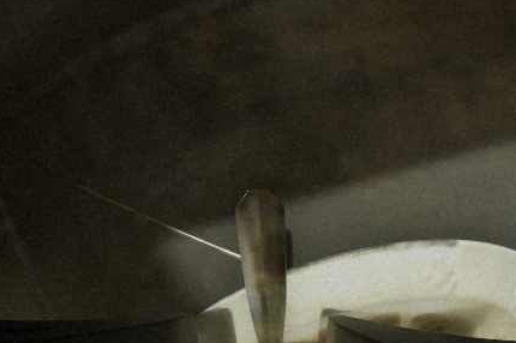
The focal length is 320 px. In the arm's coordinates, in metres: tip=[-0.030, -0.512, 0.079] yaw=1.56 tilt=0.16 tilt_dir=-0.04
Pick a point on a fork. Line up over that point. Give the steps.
Fork: at (252, 229)
Where the gripper would land: (269, 274)
Gap right in the picture ≈ -0.004 m
Gap up in the picture ≈ 0.017 m
Picture right, in the arm's axes = (cos(yaw), sin(yaw)) = (cos(1.56), sin(1.56)) = (0.011, 1.000)
Picture up, in the arm's axes = (-sin(yaw), cos(yaw)) = (-1.000, 0.011)
Move = gap right × picture right + gap up × picture up = -0.004 × (0.011, 1.000) + 0.017 × (-1.000, 0.011) = (-0.017, -0.004) m
Target = tip + move = (-0.030, -0.512) + (-0.017, -0.004) = (-0.047, -0.516) m
Distance to move = √((-0.017)² + (-0.004)²) = 0.017 m
Lined up before the move (within 0.02 m)? 0.017 < 0.02, so yes
